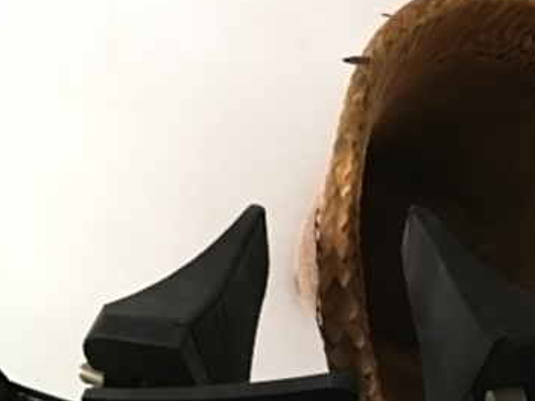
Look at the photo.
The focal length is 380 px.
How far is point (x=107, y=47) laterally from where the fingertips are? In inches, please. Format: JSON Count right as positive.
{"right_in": -9.8}
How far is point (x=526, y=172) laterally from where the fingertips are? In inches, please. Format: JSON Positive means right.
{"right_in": 6.2}
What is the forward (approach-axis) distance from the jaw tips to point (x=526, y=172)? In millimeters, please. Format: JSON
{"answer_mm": 150}
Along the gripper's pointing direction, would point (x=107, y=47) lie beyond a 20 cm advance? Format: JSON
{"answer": true}
